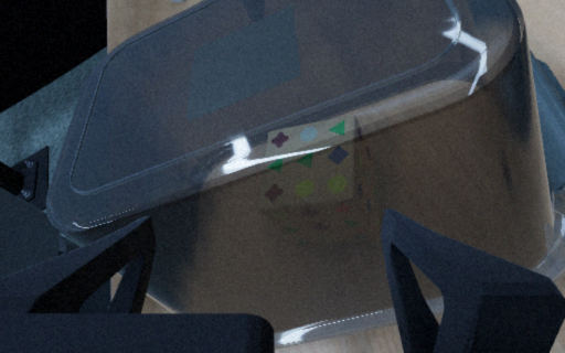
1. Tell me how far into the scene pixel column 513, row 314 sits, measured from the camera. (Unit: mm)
I'd estimate 100 mm.
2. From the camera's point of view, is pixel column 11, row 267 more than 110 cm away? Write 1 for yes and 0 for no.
0
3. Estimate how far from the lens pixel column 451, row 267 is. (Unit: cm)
The camera is 11.1 cm from pixel column 451, row 267.
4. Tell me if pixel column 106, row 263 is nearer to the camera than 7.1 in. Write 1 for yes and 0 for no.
1
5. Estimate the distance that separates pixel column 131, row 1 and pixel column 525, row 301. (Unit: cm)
approx 61.5 cm
